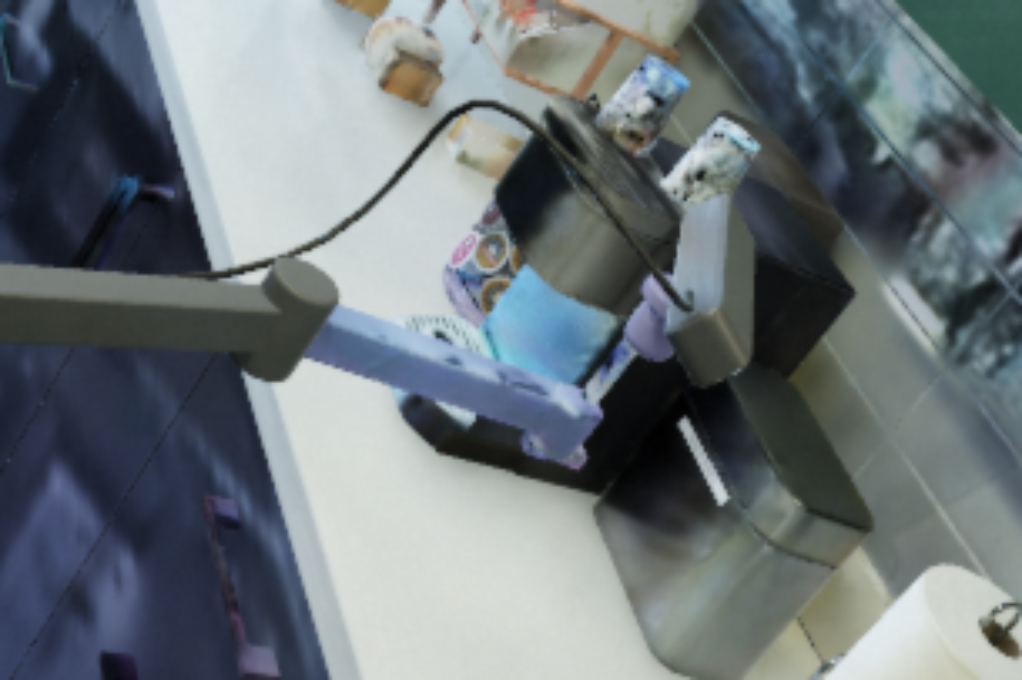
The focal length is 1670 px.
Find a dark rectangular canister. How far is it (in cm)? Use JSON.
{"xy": [742, 594], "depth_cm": 152.6}
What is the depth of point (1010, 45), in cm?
133.7
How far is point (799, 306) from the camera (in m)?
1.668
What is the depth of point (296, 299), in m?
0.741
